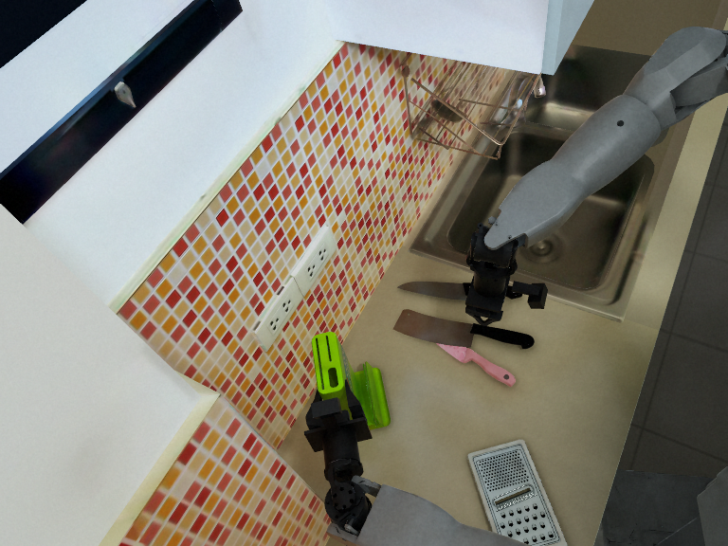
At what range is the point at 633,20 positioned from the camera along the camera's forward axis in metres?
1.734

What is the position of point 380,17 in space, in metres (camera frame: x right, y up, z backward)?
(0.024, 0.367, -0.798)

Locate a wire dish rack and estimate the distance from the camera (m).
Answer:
(443, 109), 1.240 m

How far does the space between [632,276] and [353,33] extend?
80.2 centimetres

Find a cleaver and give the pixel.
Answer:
(417, 325)

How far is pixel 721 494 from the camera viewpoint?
1024 mm

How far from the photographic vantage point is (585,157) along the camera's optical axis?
0.883 metres

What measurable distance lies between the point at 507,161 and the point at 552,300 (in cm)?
55.7

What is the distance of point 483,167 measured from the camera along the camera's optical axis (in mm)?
1498

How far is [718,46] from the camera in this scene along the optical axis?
854mm

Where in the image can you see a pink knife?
(497,371)

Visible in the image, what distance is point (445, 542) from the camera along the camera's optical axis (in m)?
0.744

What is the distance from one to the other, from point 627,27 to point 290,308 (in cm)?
145.1

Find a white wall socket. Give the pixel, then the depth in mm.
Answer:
[284,300], 954 mm

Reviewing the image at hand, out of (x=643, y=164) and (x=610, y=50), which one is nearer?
(x=643, y=164)

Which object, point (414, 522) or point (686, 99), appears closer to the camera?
point (414, 522)

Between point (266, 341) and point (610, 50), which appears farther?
point (610, 50)

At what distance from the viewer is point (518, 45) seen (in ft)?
2.379

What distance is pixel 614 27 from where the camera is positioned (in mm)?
1731

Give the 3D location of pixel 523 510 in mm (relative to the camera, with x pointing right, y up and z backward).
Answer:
(280, -417, -975)

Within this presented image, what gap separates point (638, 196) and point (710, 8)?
0.825m
